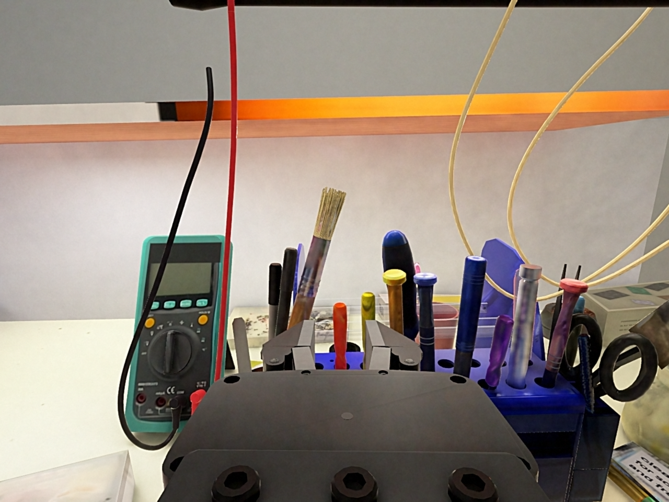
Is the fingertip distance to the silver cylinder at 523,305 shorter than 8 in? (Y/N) Y.
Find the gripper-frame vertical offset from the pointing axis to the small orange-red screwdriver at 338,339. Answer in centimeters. 2.0 cm down.
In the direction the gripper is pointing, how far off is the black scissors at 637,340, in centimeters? 0.8 cm.
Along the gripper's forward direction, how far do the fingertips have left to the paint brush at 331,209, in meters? 0.045 m.
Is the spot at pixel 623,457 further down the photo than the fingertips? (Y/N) Y.
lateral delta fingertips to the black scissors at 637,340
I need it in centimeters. 17.8 cm to the right.
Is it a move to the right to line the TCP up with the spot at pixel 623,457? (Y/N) Y.
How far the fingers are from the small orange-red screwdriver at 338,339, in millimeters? 58 mm.
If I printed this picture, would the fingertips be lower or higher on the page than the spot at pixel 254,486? Higher.
